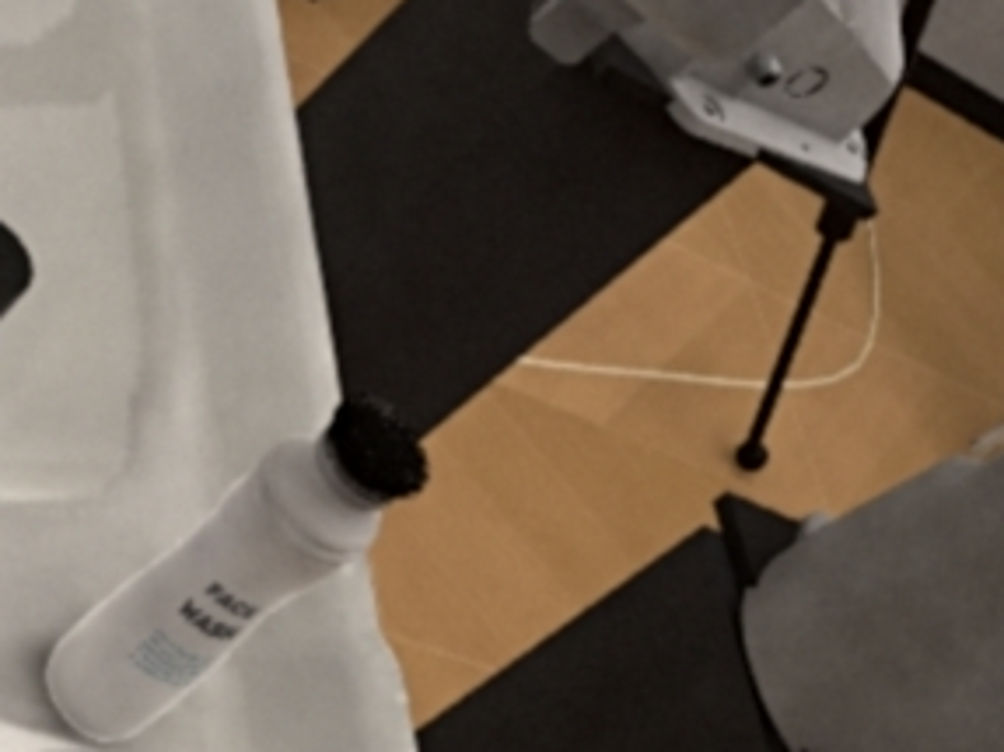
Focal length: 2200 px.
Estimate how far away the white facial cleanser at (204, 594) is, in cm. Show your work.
True size ~ 3.4 cm
Opposite edges: (166, 552), (244, 638)
Apparent size = sqrt((244 - 166)**2 + (638 - 552)**2) = 116 px
Depth = focal length * true size / apparent size = 2200 * 3.4 / 116 = 64.5 cm
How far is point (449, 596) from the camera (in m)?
2.106
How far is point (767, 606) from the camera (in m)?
0.871
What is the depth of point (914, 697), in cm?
81.8
